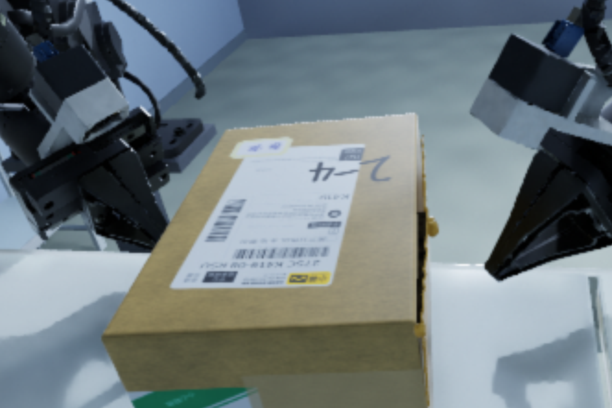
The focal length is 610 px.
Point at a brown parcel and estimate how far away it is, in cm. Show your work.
Location: (266, 329)
Opposite edges: (120, 302), (431, 298)
Size in pixels = √((431 − 120)² + (302 − 298)²) = 311 px
True size ≈ 13.7 cm
Distance = focal length × true size ÷ size in pixels = 610 × 13.7 ÷ 311 = 26.9 cm
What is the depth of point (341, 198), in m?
0.322
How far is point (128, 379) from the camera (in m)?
0.264
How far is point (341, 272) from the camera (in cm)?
27.0
